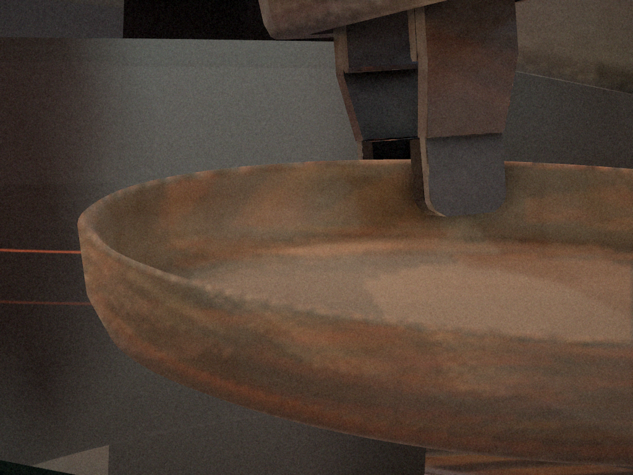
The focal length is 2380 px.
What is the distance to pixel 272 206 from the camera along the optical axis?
1.761ft

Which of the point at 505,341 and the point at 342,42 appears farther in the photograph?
the point at 342,42

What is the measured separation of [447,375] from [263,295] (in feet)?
0.372

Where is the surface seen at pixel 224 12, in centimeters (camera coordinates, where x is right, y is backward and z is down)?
(-5.2, -133.2, -12.6)

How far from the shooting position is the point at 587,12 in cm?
89.2

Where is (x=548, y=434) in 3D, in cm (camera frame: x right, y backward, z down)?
(3.7, -38.0, 3.1)

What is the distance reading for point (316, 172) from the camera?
0.545 meters

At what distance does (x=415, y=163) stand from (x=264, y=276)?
0.169 feet

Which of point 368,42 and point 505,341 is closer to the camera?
point 505,341

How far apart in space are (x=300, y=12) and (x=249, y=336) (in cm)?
21.8

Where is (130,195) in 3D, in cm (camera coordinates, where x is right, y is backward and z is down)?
(-3.9, -49.6, -0.9)

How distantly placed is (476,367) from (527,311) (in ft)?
0.358

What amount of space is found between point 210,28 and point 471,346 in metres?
0.979

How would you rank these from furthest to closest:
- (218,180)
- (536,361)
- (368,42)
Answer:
1. (368,42)
2. (218,180)
3. (536,361)

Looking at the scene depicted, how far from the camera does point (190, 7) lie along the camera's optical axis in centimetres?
136.2

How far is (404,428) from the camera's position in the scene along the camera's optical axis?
387 mm

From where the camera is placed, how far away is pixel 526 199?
1.837 feet

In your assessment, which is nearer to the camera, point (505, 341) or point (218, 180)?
point (505, 341)

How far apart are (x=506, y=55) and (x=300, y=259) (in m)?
0.064

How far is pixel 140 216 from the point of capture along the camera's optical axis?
499 mm

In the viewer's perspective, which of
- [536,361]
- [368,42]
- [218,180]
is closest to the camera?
[536,361]

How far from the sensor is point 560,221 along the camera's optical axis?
55.9 centimetres

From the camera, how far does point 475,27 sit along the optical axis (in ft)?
1.706
